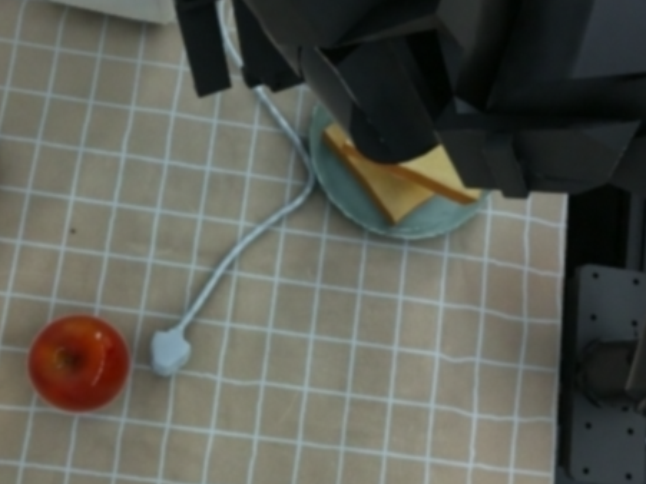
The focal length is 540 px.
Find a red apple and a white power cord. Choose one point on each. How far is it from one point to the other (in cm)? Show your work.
Red apple: pixel (73, 377), depth ≈ 40.5 cm
White power cord: pixel (168, 354), depth ≈ 44.5 cm
Gap across the image ≈ 6.5 cm
Depth gap = 44.5 − 40.5 = 4.0 cm
Straight-line distance = √(gap across the image² + depth gap²) = √(6.5² + 4.0²) = 7.6 cm
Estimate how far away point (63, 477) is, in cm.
46.3
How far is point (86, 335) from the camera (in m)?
0.413
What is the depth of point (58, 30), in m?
0.515
